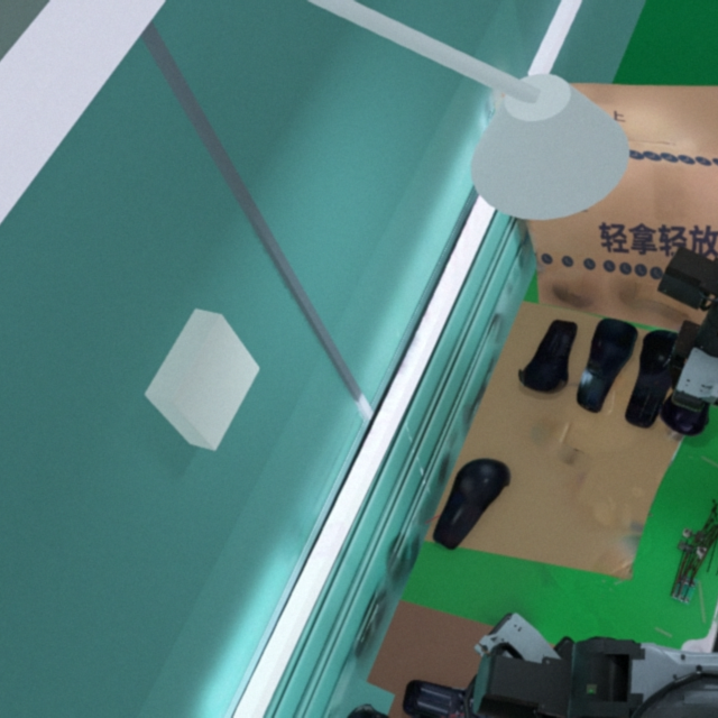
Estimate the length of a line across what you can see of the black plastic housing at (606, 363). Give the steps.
Physical span ≈ 14.8 cm
Endpoints: (591, 412), (620, 319)
Apparent span = √((620 − 591)² + (412 − 319)²) = 97 px
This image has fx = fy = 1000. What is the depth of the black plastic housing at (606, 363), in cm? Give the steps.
Distance from the camera = focal length × physical span / apparent span = 1000 × 14.8 / 97 = 152.6 cm
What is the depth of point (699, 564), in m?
1.309
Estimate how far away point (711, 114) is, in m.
1.209
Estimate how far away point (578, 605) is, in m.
1.320
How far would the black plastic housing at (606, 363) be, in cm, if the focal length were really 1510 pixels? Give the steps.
Distance from the camera = focal length × physical span / apparent span = 1510 × 14.8 / 97 = 230.4 cm
